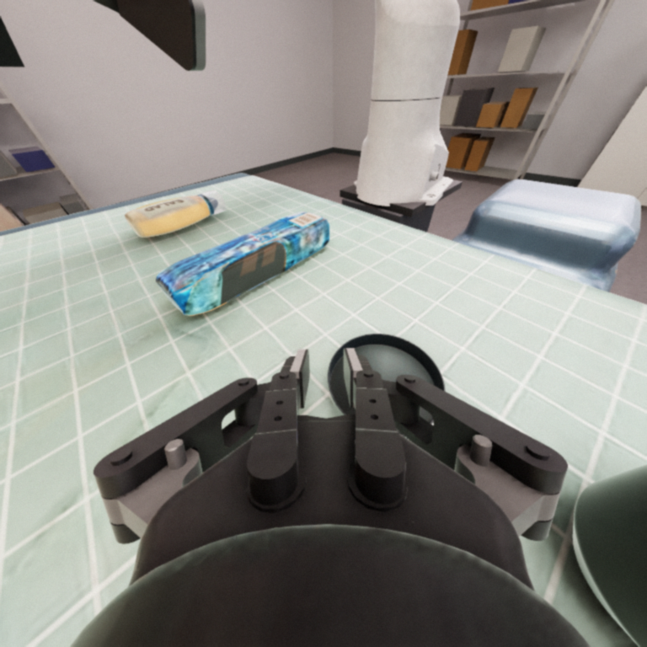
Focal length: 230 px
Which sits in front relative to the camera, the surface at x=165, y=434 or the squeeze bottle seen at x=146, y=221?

It's the surface at x=165, y=434.

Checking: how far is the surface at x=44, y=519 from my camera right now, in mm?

That's 131 millimetres.

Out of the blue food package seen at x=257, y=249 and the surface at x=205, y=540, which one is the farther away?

The blue food package seen at x=257, y=249 is more distant.

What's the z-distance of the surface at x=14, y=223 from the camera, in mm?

Approximately 460 millimetres.

